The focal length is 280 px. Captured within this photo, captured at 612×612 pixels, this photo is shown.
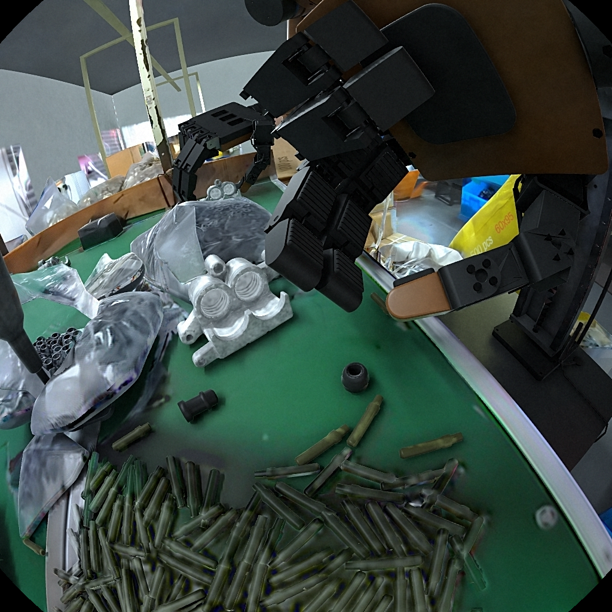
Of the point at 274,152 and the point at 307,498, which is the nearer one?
the point at 307,498

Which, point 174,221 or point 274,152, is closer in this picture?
point 174,221

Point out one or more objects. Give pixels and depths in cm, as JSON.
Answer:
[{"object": "black hollow cylinder", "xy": [193, 405], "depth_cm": 14.8}, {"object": "silver metal housing", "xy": [225, 307], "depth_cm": 21.1}]

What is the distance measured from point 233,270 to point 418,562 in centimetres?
21.5

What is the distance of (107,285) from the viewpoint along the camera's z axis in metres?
0.228

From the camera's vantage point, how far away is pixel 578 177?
92 millimetres

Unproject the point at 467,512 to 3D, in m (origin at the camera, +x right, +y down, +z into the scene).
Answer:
(0.071, 0.090, 0.083)

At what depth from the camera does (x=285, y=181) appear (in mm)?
1517

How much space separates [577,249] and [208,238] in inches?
23.52

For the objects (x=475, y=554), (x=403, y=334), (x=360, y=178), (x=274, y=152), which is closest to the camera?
(x=475, y=554)

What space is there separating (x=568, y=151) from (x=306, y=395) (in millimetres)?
192

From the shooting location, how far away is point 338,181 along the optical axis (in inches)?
6.56

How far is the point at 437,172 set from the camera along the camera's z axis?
145mm

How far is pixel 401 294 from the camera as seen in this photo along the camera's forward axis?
0.400 ft

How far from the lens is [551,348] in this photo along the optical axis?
40.0 cm

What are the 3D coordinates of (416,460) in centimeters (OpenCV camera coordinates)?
(5.4, 7.6, 11.5)

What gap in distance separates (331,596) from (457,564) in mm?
52

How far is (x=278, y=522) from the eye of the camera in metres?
0.096
